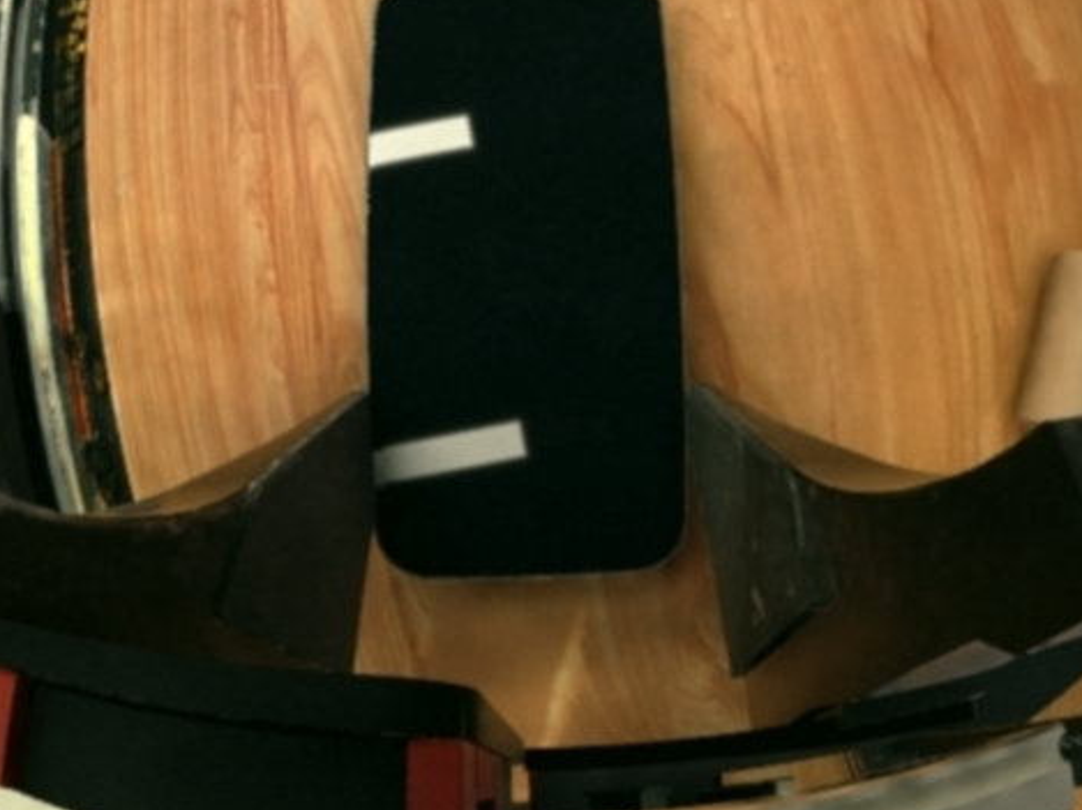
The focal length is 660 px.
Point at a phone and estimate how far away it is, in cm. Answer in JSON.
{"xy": [547, 328], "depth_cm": 14.1}
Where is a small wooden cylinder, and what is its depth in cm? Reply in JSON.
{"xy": [1071, 285], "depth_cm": 13.9}
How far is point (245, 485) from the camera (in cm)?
8.6
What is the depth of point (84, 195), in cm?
16.4
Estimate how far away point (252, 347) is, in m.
0.158
